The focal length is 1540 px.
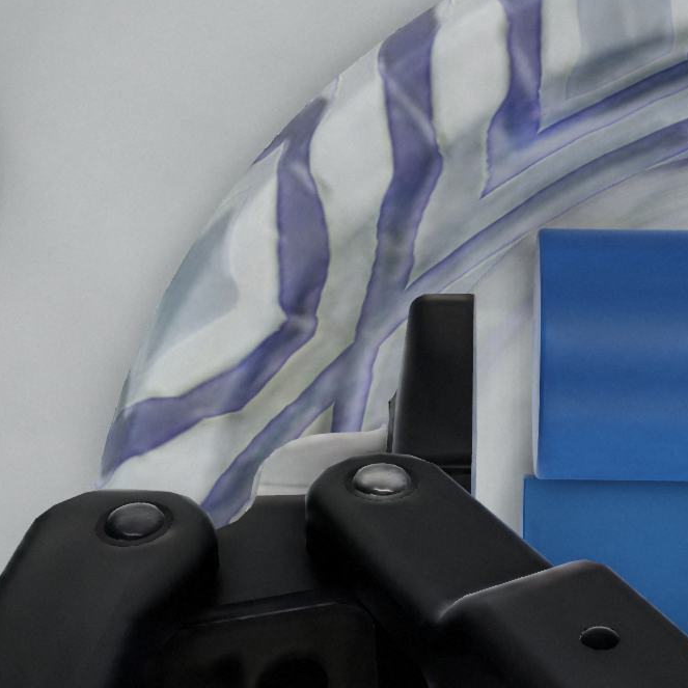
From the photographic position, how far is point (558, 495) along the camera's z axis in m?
0.173

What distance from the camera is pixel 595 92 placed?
154 millimetres

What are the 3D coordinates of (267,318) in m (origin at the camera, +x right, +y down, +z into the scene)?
(-0.007, -0.003, 0.152)

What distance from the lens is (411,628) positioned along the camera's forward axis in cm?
10.6

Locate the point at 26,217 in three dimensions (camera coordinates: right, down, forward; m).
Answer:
(-0.039, -0.016, 0.194)

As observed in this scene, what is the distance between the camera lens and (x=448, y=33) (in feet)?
0.479

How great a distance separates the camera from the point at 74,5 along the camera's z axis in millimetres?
188

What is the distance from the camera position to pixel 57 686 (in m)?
0.100

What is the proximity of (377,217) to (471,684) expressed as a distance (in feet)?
0.210

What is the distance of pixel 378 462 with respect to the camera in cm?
12.3

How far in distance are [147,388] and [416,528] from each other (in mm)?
48

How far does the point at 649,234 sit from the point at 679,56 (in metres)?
0.024

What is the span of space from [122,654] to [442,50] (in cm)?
6.8

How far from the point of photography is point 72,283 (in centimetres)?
19.5

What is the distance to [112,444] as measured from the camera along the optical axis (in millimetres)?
159

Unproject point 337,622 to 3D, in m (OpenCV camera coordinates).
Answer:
(0.000, 0.021, 0.117)

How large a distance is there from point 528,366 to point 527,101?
0.048 metres
